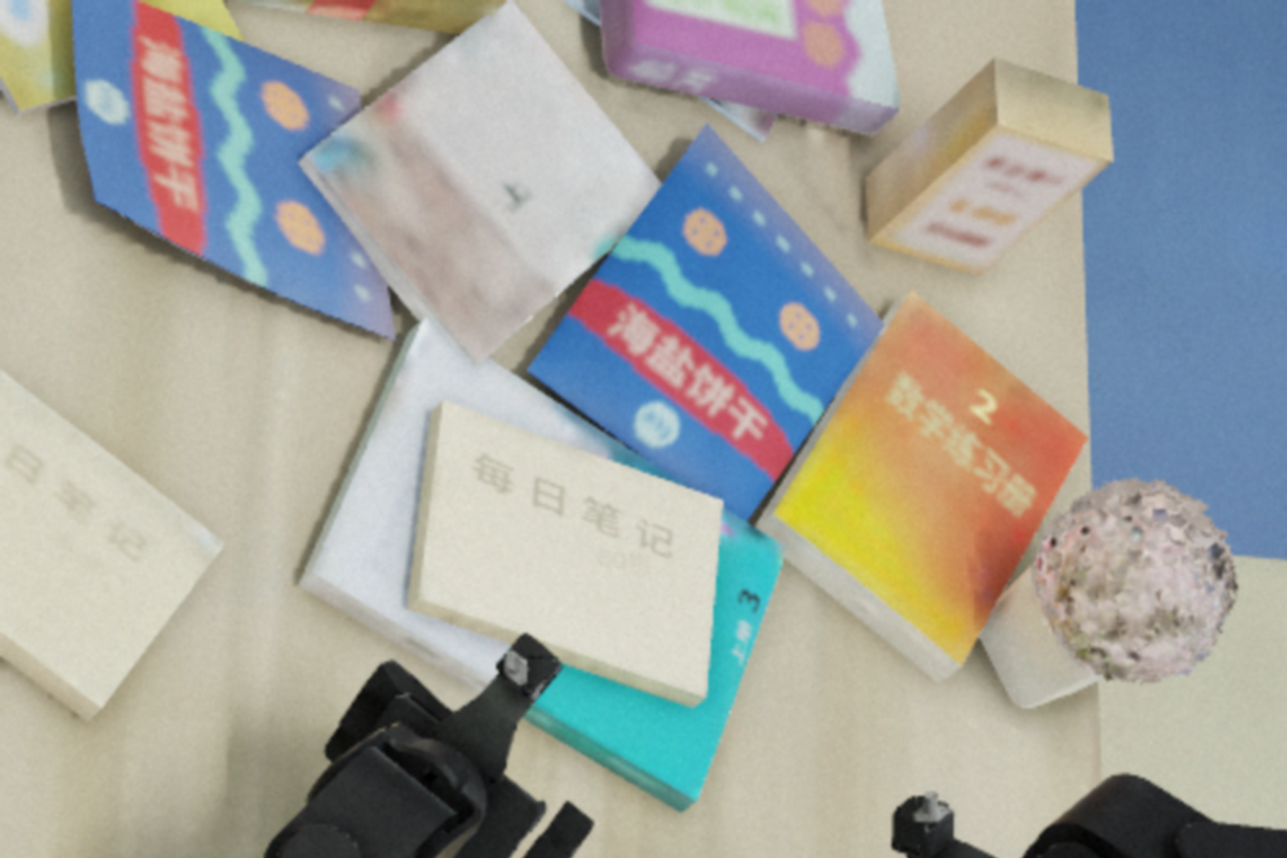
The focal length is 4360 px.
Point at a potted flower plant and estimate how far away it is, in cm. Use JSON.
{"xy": [1128, 562], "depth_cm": 265.5}
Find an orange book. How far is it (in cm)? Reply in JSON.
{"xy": [973, 440], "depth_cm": 280.8}
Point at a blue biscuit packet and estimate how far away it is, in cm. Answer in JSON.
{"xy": [184, 96], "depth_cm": 258.7}
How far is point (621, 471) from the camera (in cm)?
263.1
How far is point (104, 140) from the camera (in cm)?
254.3
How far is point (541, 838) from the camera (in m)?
2.358
